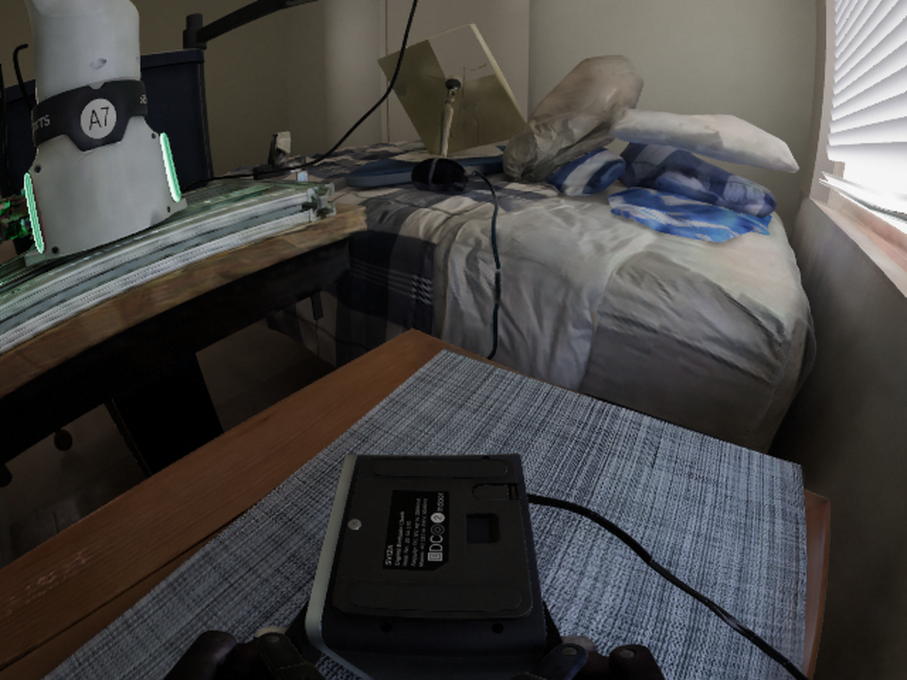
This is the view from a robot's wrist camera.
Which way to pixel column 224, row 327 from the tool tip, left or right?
Left.
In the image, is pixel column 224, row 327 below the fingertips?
No.
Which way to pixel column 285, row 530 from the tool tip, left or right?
Left.
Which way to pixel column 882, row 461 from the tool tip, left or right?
Right.
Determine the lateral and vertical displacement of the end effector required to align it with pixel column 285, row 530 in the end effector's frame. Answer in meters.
0.088 m to the left, 0.014 m up.
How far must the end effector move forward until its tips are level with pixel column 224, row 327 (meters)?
0.215 m.
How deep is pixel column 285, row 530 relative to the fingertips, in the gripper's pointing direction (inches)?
2.2 in.
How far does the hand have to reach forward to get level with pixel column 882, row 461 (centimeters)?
8.5 cm.
